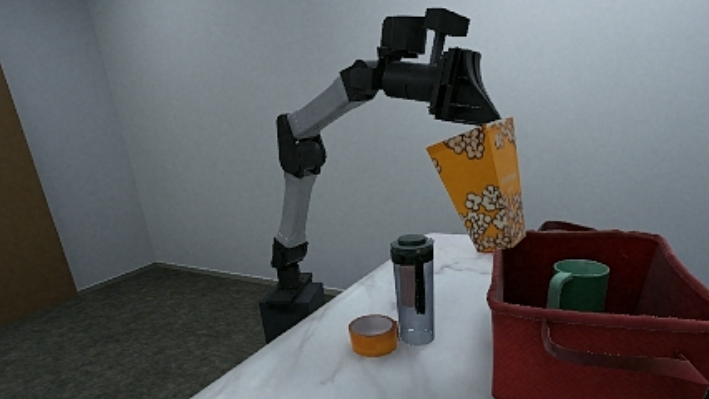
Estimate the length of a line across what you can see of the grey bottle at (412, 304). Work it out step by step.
Real size ≈ 21.5 cm
Endpoints: (412, 234), (412, 345)
Size in the image = 345 - 234 = 111 px
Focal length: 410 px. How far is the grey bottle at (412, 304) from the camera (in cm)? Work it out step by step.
Distance from the camera = focal length × real size / size in the image = 410 × 21.5 / 111 = 79.4 cm
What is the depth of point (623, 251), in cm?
76.2
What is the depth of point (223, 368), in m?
2.150
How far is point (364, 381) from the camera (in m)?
0.698
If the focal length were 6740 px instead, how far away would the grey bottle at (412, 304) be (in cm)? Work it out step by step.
Distance from the camera = focal length × real size / size in the image = 6740 × 21.5 / 111 = 1305.5 cm
